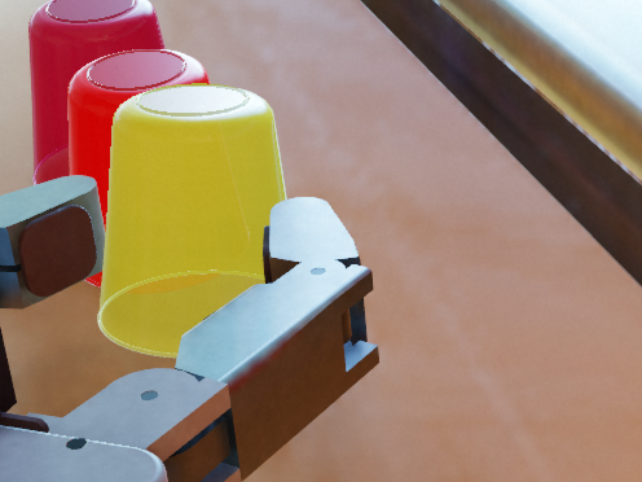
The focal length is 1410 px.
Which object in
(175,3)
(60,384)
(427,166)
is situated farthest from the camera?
(175,3)

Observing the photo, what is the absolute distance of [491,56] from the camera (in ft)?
2.594

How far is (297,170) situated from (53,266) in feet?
0.611

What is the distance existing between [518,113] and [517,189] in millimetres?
131

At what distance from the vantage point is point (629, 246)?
0.671m

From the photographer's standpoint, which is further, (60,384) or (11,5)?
(11,5)

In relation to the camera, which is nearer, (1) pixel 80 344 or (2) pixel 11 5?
(1) pixel 80 344

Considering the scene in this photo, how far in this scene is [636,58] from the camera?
641 mm

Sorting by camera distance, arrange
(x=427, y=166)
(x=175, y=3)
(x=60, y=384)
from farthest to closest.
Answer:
(x=175, y=3) → (x=427, y=166) → (x=60, y=384)

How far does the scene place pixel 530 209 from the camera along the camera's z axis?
0.632m

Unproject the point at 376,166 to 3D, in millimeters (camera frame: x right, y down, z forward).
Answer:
(26, -36, 676)

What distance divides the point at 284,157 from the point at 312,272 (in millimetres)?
248

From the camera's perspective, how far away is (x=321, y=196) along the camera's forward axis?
0.654 meters

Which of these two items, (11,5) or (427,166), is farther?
(11,5)

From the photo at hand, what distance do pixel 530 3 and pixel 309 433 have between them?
0.297m

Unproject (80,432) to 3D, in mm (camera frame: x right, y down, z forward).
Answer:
(-63, 51, 377)

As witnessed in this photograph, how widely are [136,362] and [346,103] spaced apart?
0.241m

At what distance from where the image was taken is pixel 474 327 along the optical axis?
0.554 metres

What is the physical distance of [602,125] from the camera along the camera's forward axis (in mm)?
620

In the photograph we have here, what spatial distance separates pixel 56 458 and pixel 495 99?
48.4 centimetres

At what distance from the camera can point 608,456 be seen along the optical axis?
48.1cm

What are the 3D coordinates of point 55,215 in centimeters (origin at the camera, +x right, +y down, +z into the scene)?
(-9.5, -0.9, 51.3)

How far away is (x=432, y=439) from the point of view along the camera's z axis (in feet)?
1.626
